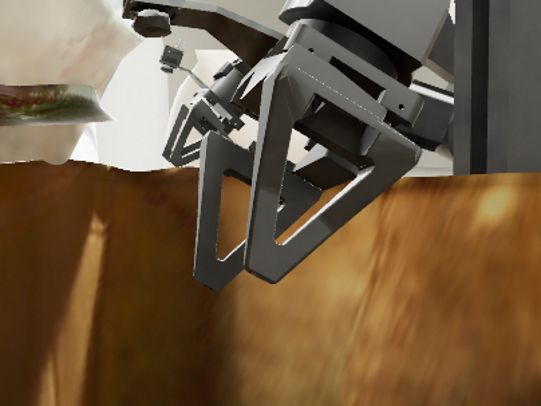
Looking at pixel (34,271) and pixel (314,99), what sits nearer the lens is pixel (314,99).
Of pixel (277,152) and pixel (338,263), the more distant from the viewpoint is pixel (338,263).
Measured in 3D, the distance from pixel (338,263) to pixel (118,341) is 176 millimeters.
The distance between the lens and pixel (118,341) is 604 millimeters.
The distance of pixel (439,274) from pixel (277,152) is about 186 millimeters.
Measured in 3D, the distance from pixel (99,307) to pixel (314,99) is 325 millimeters.
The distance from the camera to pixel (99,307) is 612 millimeters.
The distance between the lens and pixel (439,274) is 486 millimeters.
